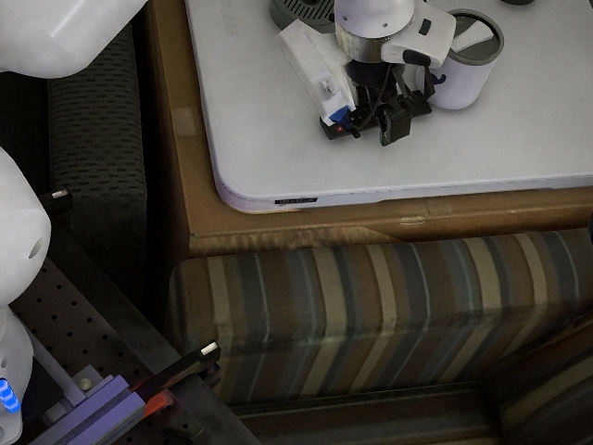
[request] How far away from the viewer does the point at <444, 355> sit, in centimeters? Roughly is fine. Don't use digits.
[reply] One hundred thirty-two centimetres.
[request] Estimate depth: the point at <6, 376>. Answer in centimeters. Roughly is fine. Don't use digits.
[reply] Eighty-two centimetres.
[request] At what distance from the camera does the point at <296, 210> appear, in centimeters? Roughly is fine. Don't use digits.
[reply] One hundred twenty-four centimetres.
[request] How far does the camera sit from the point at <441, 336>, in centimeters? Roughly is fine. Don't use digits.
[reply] One hundred twenty-six centimetres.
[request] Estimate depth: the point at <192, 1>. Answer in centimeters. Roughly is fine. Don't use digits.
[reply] One hundred thirty-five centimetres.
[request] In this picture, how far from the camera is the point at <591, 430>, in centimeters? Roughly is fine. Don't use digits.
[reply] One hundred twenty centimetres.
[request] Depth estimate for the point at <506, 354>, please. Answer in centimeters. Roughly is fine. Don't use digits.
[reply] One hundred thirty-six centimetres.
